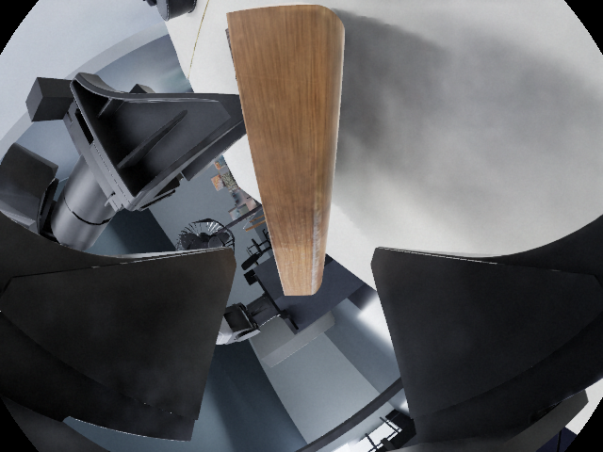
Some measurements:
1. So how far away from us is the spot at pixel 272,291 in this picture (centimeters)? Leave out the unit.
49.9
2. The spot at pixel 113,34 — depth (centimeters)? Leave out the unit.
53.2
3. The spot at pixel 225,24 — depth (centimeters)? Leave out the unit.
20.4
